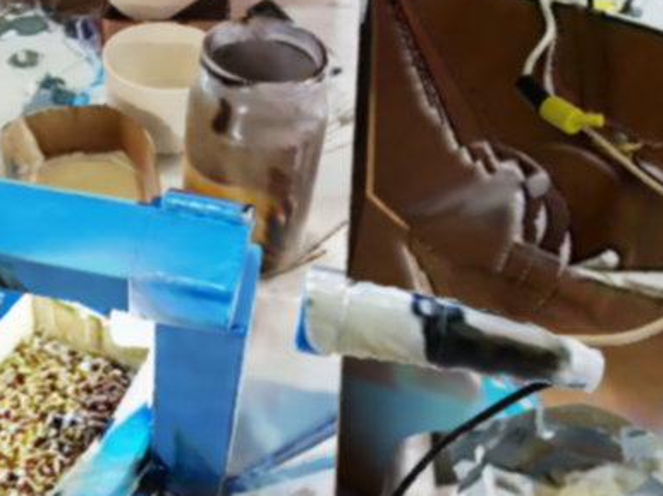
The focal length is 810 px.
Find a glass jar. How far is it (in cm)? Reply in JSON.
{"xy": [248, 86], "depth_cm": 51.5}
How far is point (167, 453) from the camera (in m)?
0.48
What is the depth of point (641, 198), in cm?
137.1
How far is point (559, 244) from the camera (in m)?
1.50
